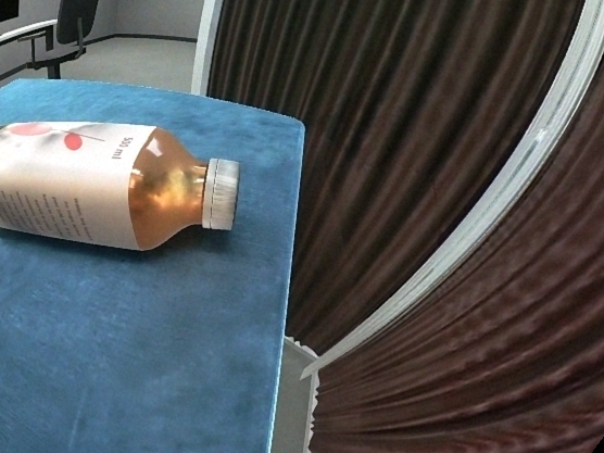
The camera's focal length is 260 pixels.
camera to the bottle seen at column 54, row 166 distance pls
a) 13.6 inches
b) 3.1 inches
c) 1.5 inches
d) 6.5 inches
b
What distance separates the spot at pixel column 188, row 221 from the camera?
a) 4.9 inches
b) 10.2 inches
a
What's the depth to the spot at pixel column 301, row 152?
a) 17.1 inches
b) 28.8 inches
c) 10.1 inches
c
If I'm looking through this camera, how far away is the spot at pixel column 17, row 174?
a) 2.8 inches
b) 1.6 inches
a
